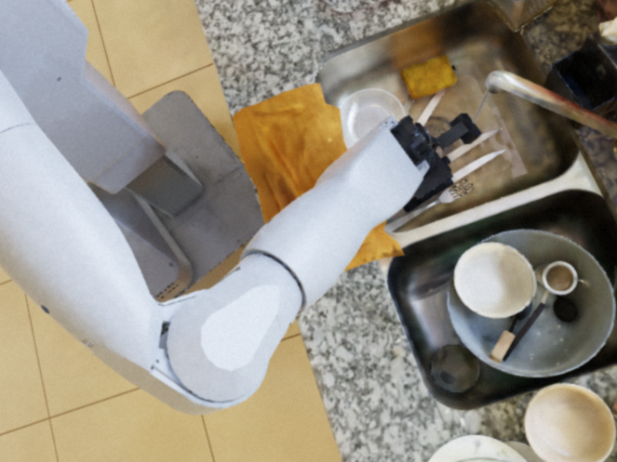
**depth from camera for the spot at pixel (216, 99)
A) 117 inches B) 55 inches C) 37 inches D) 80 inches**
D) 80 inches

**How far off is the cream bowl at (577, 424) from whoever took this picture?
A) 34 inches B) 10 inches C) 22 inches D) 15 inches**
A) 34 inches

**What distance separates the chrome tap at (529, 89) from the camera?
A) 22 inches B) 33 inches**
B) 33 inches

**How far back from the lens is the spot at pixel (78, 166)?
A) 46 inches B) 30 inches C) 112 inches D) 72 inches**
A) 46 inches

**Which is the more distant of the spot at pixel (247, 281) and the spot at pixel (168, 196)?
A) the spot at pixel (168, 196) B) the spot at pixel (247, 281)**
A) the spot at pixel (168, 196)

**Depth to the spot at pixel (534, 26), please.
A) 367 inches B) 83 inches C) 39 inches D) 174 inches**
C) 39 inches

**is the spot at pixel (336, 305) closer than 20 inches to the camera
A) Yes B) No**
B) No

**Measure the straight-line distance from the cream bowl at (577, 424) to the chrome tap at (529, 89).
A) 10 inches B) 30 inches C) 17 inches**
C) 17 inches

